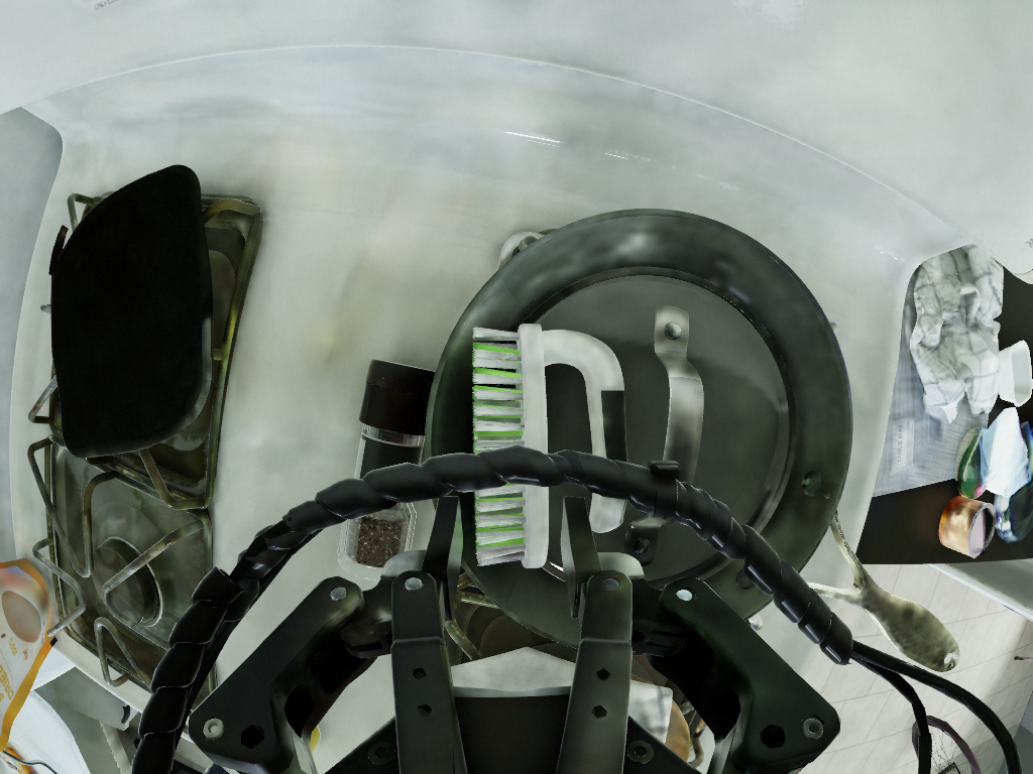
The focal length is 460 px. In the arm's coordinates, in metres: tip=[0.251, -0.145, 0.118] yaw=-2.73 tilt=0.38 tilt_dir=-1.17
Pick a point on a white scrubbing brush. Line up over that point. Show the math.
White scrubbing brush: at (570, 346)
Going straight down, the gripper lands at: (514, 494)
Offset right in the image: about 0.023 m
Offset up in the image: about 0.061 m
Image right, in the arm's axes = (cos(yaw), sin(yaw)) = (cos(-2.73), sin(-2.73)) = (-0.916, -0.400)
Image up, in the arm's axes = (-sin(yaw), cos(yaw)) = (0.400, -0.916)
Move = offset right * image right + offset up * image up = 0.023 * (-0.916, -0.400) + 0.061 * (0.400, -0.916) = (0.003, -0.065) m
Goal = tip + move = (0.251, -0.145) + (0.003, -0.065) = (0.254, -0.210) m
Distance to move = sqrt(0.003^2 + (-0.065)^2) = 0.065 m
Lined up to begin with (within 0.02 m)? 0.065 >= 0.02, so no
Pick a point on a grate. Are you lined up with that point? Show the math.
Grate: at (167, 496)
Going straight down, the gripper lands at: (514, 494)
Offset right in the image: about -0.224 m
Offset up in the image: about -0.026 m
Image right, in the arm's axes = (cos(yaw), sin(yaw)) = (cos(-2.73), sin(-2.73)) = (-0.916, -0.400)
Image up, in the arm's axes = (-sin(yaw), cos(yaw)) = (0.400, -0.916)
Move = offset right * image right + offset up * image up = -0.224 * (-0.916, -0.400) + (-0.026) * (0.400, -0.916) = (0.195, 0.113) m
Goal = tip + move = (0.251, -0.145) + (0.195, 0.113) = (0.446, -0.032) m
Distance to move = sqrt(0.195^2 + 0.113^2) = 0.225 m
Lined up (within 0.02 m)? 0.225 >= 0.02, so no
